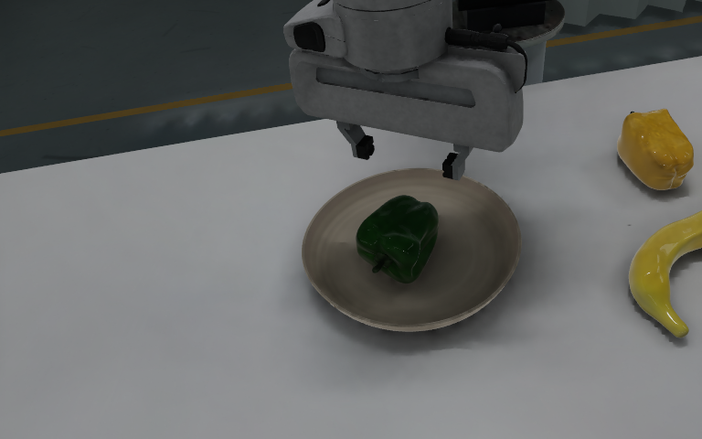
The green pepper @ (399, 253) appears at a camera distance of 538mm.
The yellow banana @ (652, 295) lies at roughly 506mm from the camera.
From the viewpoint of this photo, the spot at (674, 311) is 498mm away.
